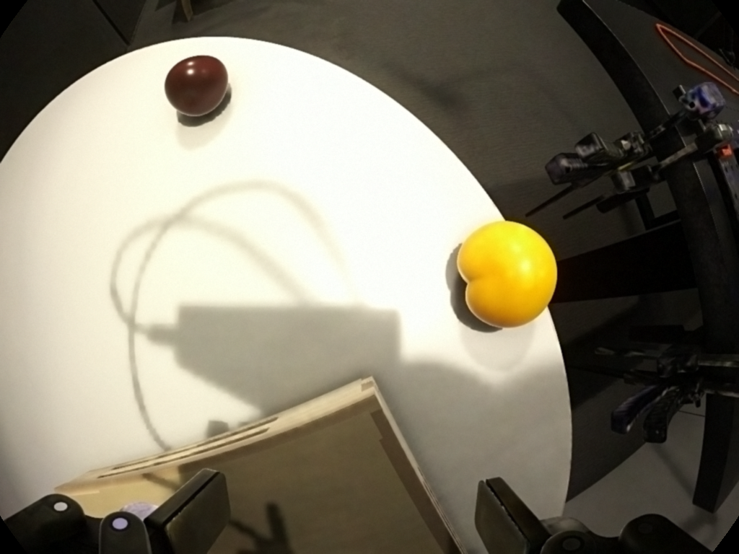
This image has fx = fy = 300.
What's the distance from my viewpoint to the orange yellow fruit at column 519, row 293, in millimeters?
Around 141 mm
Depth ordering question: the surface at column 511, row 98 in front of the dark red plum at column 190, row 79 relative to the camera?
No
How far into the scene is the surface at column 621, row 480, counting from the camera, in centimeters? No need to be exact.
Around 74 cm
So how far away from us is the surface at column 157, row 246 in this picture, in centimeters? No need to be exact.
Around 19 cm
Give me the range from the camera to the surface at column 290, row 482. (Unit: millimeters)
Around 122 mm
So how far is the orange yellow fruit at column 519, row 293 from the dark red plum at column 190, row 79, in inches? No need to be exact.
Around 10 in
